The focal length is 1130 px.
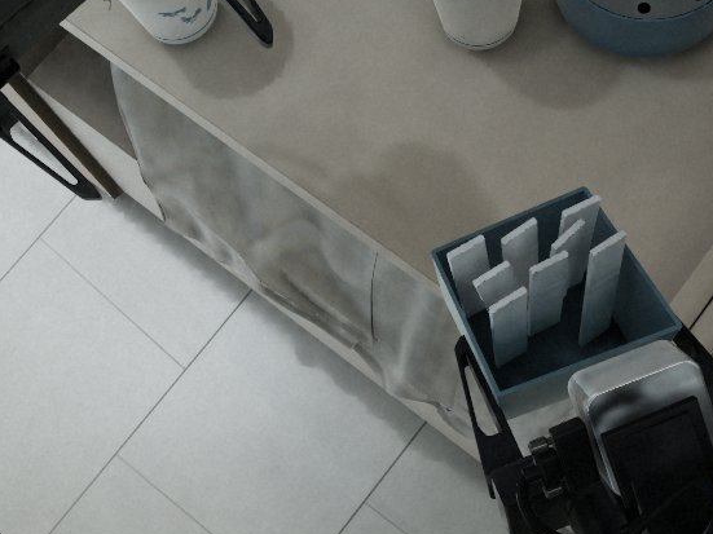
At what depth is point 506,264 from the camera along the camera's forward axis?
0.458m

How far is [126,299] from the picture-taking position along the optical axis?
1.687 metres

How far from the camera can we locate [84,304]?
1693mm

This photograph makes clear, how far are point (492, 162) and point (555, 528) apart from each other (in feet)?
0.943

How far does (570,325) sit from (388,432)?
1043 millimetres

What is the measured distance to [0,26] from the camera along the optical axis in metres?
0.485

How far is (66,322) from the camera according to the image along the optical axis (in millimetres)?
1688

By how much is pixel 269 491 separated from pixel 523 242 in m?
1.149

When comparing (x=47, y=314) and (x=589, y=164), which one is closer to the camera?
(x=589, y=164)

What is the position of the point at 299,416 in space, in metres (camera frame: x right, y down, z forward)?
(-0.080, 0.212, 1.592)

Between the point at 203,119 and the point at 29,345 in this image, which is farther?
the point at 29,345

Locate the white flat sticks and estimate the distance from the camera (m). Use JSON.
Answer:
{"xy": [522, 267], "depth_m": 0.507}

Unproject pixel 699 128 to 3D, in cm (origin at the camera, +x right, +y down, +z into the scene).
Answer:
(21.3, -8.6, 69.8)

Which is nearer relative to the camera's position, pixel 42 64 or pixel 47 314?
pixel 42 64

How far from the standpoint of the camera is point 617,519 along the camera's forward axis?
0.436 meters

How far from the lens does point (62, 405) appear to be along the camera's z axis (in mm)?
1647

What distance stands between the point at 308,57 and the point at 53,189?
1102 mm

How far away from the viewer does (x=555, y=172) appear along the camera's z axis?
70.2 centimetres
